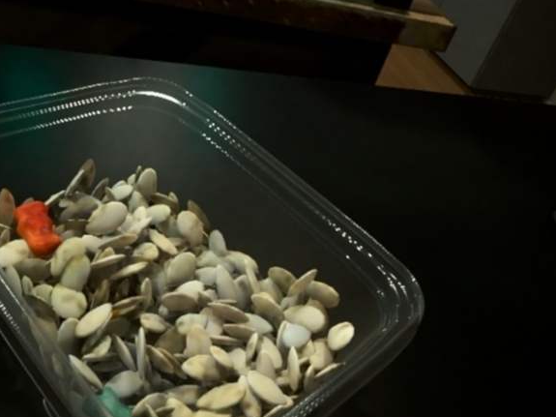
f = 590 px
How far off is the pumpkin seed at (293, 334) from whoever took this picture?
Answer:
Approx. 0.242 meters
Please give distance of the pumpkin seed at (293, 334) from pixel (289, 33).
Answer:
Approx. 0.362 meters
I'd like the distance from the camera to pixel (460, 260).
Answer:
Approx. 0.375 meters
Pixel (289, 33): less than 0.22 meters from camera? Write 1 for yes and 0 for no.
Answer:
0
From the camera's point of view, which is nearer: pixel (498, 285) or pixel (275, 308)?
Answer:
Pixel (275, 308)
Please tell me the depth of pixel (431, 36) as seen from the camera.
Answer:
Approx. 0.567 meters
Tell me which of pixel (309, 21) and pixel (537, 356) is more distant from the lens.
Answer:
Pixel (309, 21)
